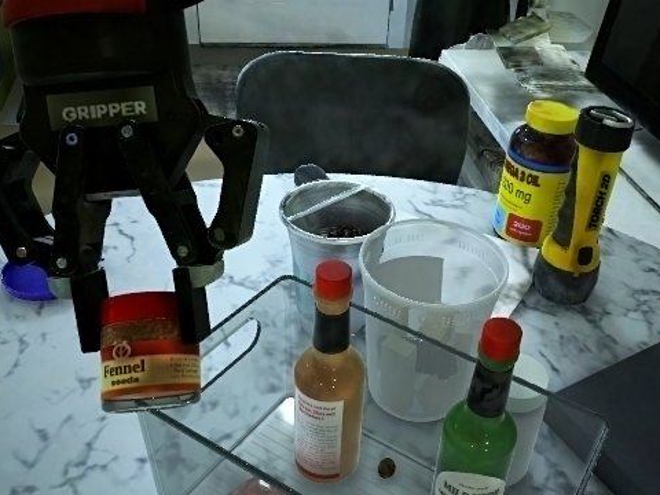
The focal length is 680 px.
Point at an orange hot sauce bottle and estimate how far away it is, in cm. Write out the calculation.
Location: (330, 451)
Endpoints: (294, 383), (365, 383)
Size in the image = 365 − 294 = 71 px
Physical size ≈ 4.8 cm
Distance = focal length × physical size / size in the image = 680 × 4.8 / 71 = 46.0 cm
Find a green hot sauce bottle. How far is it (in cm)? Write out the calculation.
Location: (466, 447)
Endpoints: (445, 416), (518, 429)
Size in the image = √((518 − 445)² + (429 − 416)²) = 74 px
Physical size ≈ 4.7 cm
Distance = focal length × physical size / size in the image = 680 × 4.7 / 74 = 43.2 cm
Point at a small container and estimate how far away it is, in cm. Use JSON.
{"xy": [132, 369], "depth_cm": 30.9}
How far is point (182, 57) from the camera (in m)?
0.310
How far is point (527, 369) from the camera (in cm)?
49.3
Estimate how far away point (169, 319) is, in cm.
32.1
